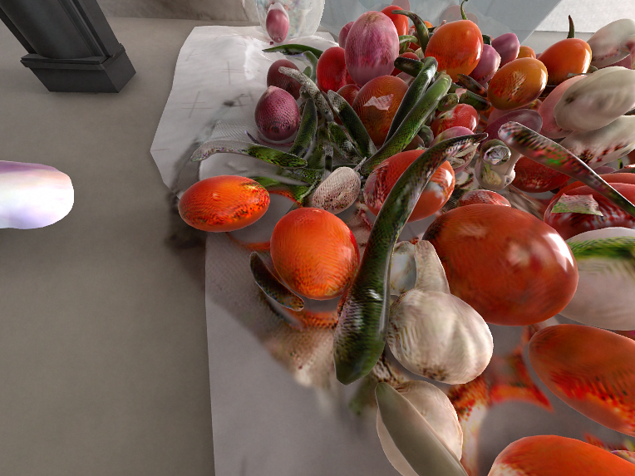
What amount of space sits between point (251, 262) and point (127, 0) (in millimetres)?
619

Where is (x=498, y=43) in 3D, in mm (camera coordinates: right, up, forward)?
(233, 252, 263)

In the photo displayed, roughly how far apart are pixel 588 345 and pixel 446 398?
58mm

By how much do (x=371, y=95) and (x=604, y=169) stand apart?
0.654 feet

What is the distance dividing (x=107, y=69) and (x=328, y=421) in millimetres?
344

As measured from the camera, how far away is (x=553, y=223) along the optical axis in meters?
0.117

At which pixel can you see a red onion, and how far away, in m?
(278, 21), 0.334 m

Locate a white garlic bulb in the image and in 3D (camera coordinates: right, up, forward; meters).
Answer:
(597,100), at (0.181, 0.089, 0.132)

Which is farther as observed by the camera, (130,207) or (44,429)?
(130,207)

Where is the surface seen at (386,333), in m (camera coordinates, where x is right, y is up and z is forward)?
(0.022, -0.030, 0.065)

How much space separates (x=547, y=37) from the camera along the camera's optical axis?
0.639 m

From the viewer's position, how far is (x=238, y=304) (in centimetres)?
10.0

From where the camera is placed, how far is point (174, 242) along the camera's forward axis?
0.121 m

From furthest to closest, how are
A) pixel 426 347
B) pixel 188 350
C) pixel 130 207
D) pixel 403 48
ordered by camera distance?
pixel 403 48
pixel 130 207
pixel 188 350
pixel 426 347

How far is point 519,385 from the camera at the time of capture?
9.2 centimetres

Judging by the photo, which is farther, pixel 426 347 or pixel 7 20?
pixel 7 20

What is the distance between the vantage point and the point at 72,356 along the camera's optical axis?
86 millimetres

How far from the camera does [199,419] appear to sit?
0.258 feet

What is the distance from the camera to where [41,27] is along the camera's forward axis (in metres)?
0.171

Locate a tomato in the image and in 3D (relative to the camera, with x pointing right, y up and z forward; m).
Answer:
(307, 244), at (-0.004, -0.002, 0.081)
